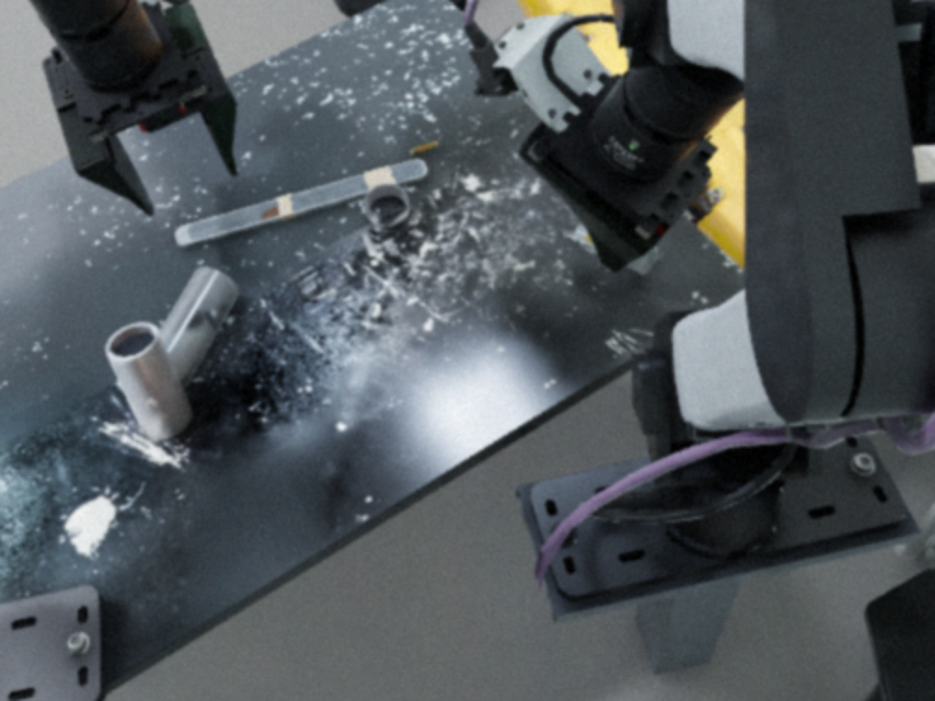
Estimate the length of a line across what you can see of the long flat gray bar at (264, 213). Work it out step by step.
Physical span ≈ 19.9 cm
Opposite edges: (176, 239), (425, 166)
Span in pixels = √((425 − 176)² + (239 − 166)²) = 259 px
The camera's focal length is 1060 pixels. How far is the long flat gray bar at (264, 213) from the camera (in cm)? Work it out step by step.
Depth = focal length × physical span / span in pixels = 1060 × 19.9 / 259 = 81.4 cm
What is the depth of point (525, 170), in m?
0.811
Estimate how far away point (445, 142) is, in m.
0.840
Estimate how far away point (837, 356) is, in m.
0.261
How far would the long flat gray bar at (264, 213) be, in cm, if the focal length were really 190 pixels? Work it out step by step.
Depth = focal length × physical span / span in pixels = 190 × 19.9 / 259 = 14.6 cm
